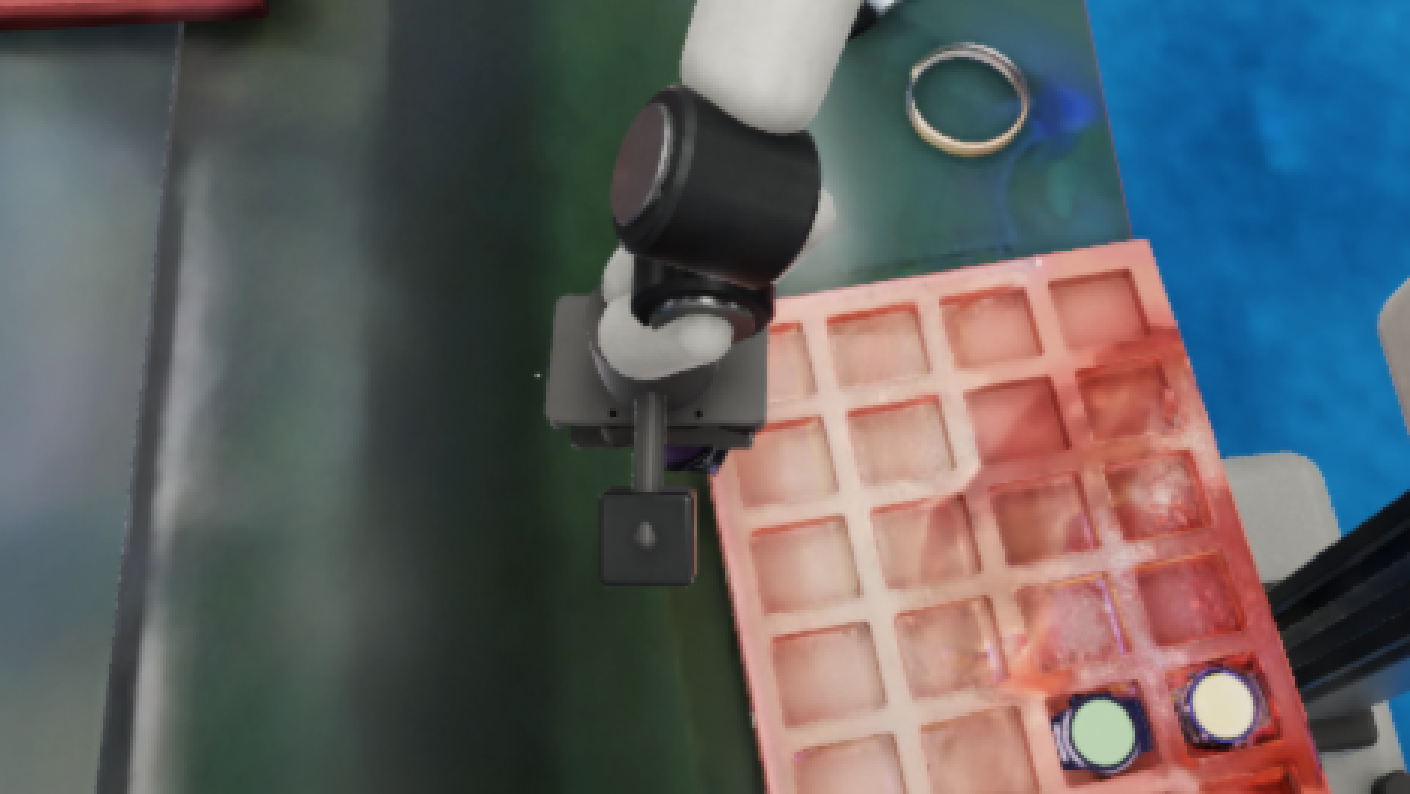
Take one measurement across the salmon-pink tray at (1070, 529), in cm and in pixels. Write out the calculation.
Real span ≈ 29.7 cm
Edges: (761, 762), (1267, 598)
Apparent span = √((1267 − 761)² + (762 − 598)²) = 532 px
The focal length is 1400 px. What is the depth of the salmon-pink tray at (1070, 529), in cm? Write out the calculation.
Depth = focal length × real span / apparent span = 1400 × 29.7 / 532 = 78.2 cm
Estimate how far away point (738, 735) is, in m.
0.767
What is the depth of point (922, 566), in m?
0.793
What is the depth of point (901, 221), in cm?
89.8
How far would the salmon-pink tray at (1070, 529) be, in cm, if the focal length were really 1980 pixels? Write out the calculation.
Depth = focal length × real span / apparent span = 1980 × 29.7 / 532 = 110.5 cm
